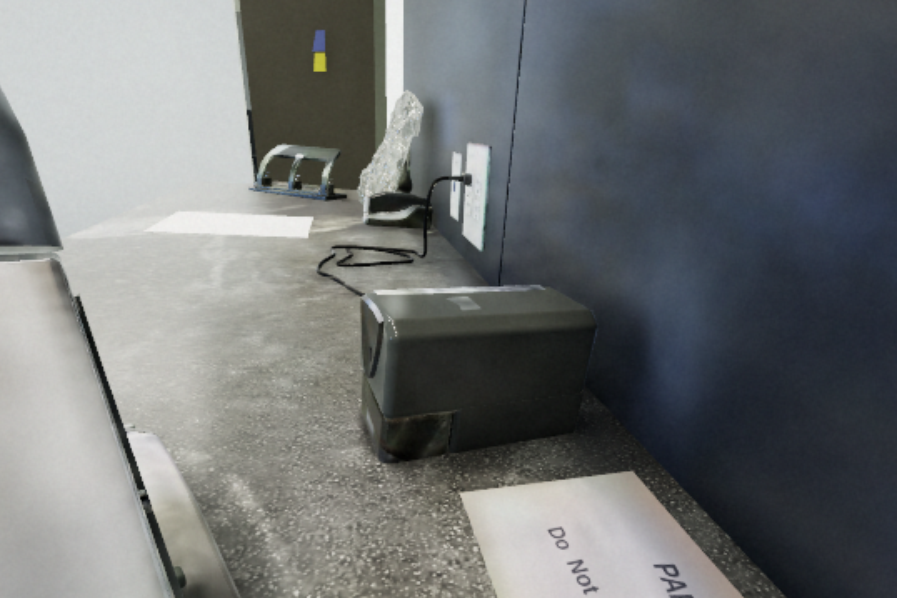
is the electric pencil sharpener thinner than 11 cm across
No
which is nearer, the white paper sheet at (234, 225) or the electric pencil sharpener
The electric pencil sharpener
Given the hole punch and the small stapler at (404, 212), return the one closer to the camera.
The small stapler
